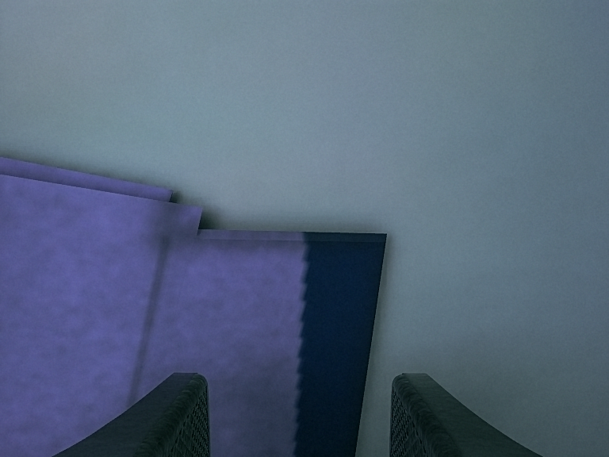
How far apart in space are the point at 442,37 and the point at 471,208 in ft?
0.127

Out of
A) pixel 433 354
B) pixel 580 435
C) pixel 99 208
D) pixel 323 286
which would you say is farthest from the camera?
pixel 580 435

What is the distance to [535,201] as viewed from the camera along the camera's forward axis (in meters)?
0.161

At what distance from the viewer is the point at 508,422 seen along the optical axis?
184 millimetres

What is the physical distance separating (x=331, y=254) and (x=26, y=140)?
0.063 metres

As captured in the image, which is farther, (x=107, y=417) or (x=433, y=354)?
(x=433, y=354)

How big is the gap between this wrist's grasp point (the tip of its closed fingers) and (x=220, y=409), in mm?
30

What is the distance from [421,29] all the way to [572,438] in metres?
0.121

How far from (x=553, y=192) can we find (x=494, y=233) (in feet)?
0.054

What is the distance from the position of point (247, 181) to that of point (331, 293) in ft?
0.100

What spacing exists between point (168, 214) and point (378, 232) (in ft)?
0.154

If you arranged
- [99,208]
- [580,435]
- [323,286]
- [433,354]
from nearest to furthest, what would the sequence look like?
[99,208] < [323,286] < [433,354] < [580,435]

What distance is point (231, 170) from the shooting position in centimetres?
14.1

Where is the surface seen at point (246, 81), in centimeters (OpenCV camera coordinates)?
(-1.1, -2.8, 13.6)

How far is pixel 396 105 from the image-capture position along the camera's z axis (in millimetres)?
144

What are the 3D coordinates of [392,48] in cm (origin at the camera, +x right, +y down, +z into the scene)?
(1.8, -3.6, 14.0)

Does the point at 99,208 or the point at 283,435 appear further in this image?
the point at 283,435

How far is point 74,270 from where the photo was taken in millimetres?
132

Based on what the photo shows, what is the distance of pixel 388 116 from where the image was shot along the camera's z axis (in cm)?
14.5

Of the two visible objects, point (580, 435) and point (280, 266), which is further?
point (580, 435)

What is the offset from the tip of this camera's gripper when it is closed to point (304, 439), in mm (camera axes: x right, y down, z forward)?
(1, 12, 34)

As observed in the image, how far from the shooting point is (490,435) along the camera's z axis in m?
0.095

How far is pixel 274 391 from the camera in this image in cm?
15.6

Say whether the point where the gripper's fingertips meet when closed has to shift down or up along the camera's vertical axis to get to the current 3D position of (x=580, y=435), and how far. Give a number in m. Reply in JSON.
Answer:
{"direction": "down", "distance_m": 0.020}

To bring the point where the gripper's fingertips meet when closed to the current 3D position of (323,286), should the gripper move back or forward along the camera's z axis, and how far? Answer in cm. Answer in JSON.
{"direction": "forward", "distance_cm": 2.0}

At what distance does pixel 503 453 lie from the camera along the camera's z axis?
0.088m

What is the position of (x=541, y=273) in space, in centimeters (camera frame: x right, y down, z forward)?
(5.7, 1.1, 16.9)
